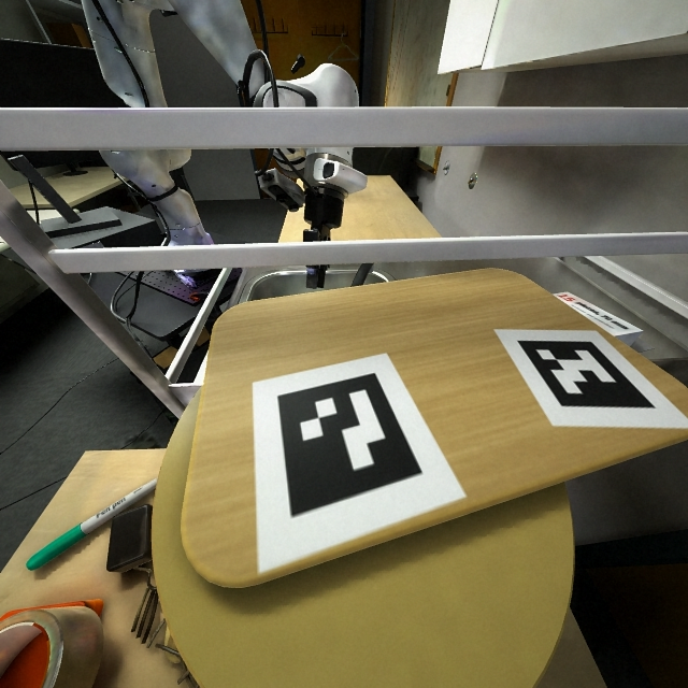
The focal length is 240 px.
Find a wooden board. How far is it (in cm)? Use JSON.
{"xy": [377, 367], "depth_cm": 13.2}
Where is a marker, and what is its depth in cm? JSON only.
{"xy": [94, 524], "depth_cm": 30.7}
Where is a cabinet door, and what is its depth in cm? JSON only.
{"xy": [469, 32], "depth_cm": 82.0}
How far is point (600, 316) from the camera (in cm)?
48.0
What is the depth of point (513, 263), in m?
0.834
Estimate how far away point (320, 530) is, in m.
0.082
